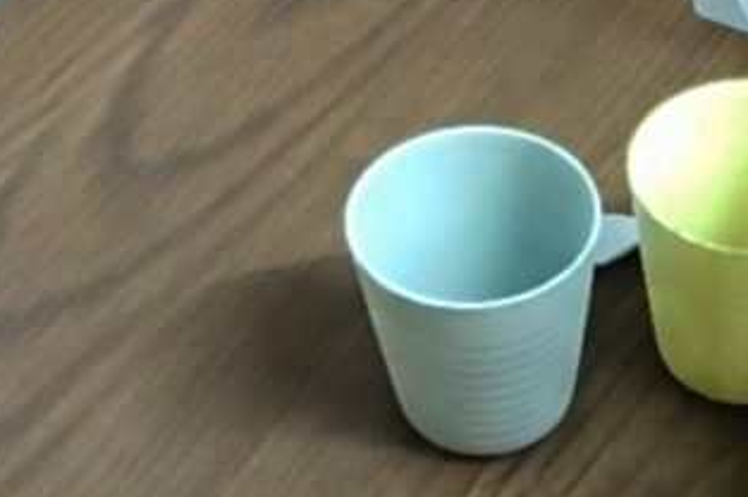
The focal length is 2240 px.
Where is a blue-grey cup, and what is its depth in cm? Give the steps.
Position in the image: (460, 216)
Endpoints: (441, 446), (485, 127)
Size in pixels = √((485 − 441)² + (446 − 127)²) = 322 px
Physical size ≈ 10.1 cm
Distance = focal length × physical size / size in pixels = 2240 × 10.1 / 322 = 70.3 cm
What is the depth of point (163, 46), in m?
0.847
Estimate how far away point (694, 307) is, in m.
0.689
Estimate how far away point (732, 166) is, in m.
0.729
